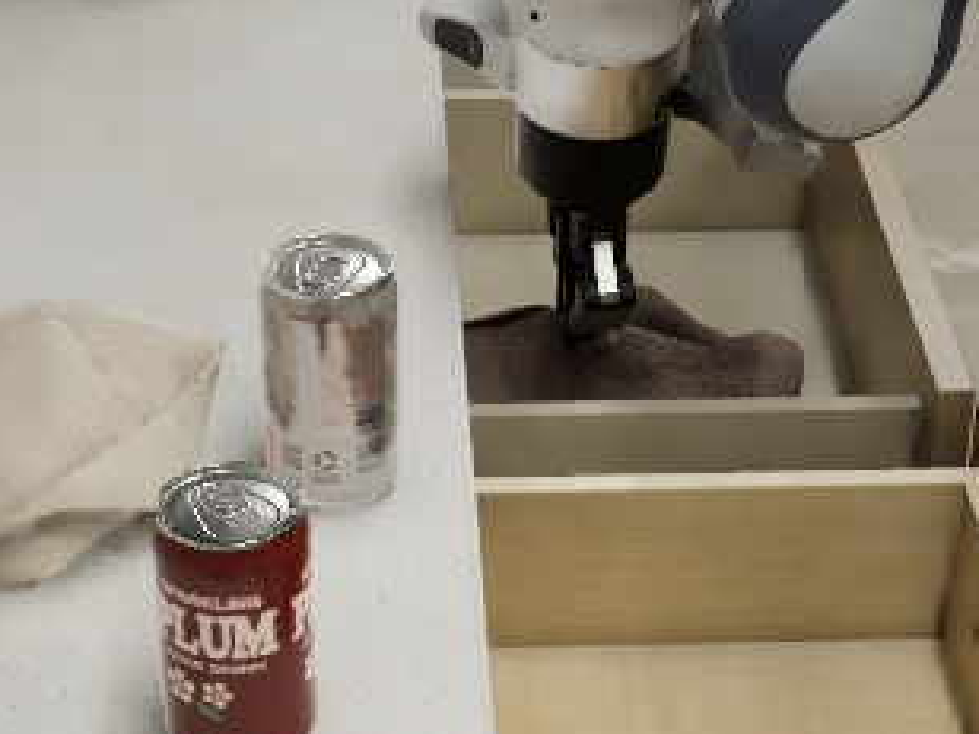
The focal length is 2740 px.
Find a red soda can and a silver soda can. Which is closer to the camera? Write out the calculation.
Red soda can: at (262, 608), depth ≈ 97.5 cm
Silver soda can: at (348, 351), depth ≈ 111.6 cm
Depths: 97.5 < 111.6
Closer: red soda can
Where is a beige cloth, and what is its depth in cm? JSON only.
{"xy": [36, 471], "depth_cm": 109.9}
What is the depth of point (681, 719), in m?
1.29
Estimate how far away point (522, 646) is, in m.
1.34
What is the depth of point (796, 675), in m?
1.32
